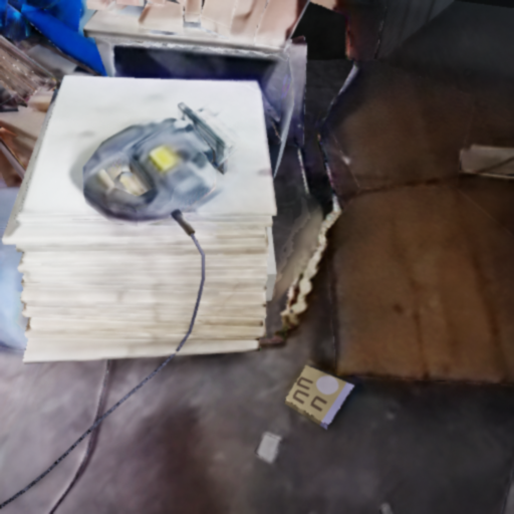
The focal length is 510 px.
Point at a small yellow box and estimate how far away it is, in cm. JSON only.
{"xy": [313, 401], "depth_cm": 98.6}
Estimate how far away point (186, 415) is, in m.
0.968
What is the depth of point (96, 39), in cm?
124.1
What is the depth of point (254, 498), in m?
0.884
